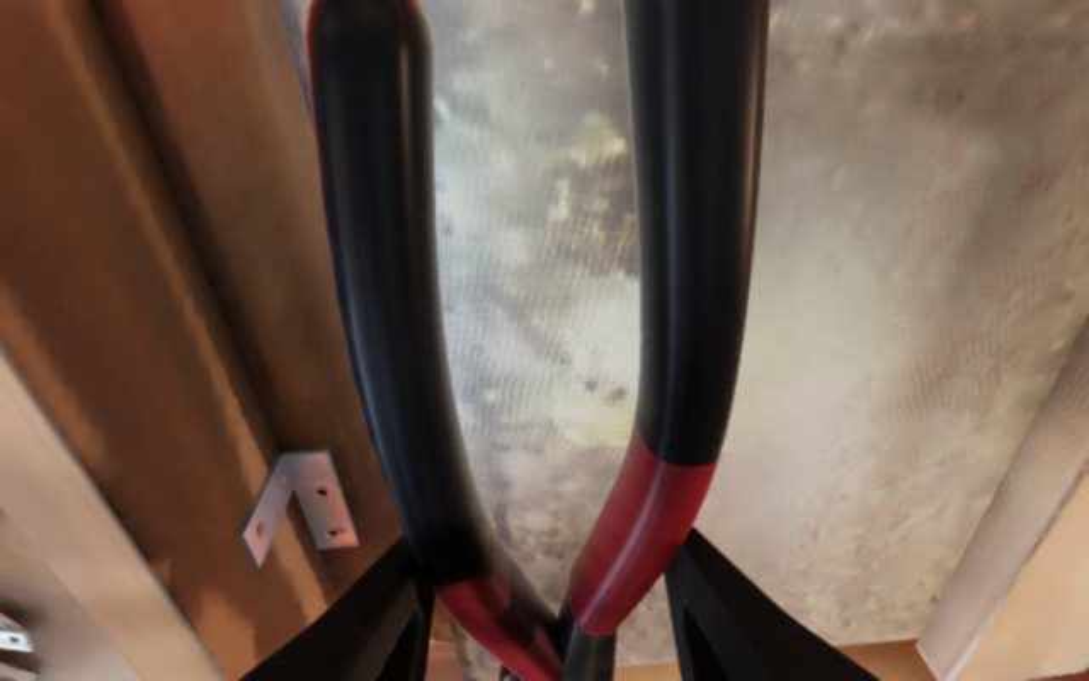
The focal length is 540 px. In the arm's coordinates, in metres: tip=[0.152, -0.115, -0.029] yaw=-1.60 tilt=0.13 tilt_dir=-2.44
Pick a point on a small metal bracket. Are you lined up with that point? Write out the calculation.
Small metal bracket: pixel (305, 472)
Going straight down, the gripper lands at: (539, 461)
Error right in the picture ≈ -0.064 m
Error up in the picture ≈ -0.018 m
Picture right, in the arm's axes = (cos(yaw), sin(yaw)) = (cos(-1.60), sin(-1.60)) = (-0.029, -1.000)
Picture up, in the arm's axes = (-sin(yaw), cos(yaw)) = (1.000, -0.029)
Move = error right × picture right + error up × picture up = -0.064 × (-0.029, -1.000) + (-0.018) × (1.000, -0.029) = (-0.016, 0.065) m
New position = tip + move = (0.152, -0.115) + (-0.016, 0.065) = (0.136, -0.050) m
Distance to move = √((-0.016)² + 0.065²) = 0.067 m
Lined up (within 0.02 m)? 0.067 ≥ 0.02, so no
